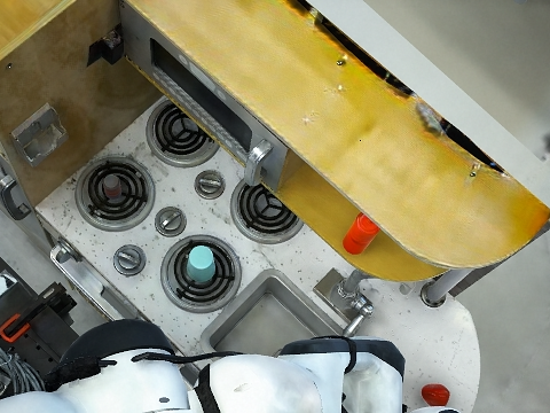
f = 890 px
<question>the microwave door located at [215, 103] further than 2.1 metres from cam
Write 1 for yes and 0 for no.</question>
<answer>0</answer>
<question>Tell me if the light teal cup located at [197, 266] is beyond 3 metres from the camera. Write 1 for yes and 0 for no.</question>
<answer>0</answer>
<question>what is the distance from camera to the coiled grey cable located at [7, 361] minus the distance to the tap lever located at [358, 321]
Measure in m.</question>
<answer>About -0.2 metres.</answer>
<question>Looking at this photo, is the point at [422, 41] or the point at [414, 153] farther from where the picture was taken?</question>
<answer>The point at [422, 41] sits farther back.</answer>
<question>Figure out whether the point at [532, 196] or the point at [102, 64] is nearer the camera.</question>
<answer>The nearer one is the point at [532, 196].</answer>
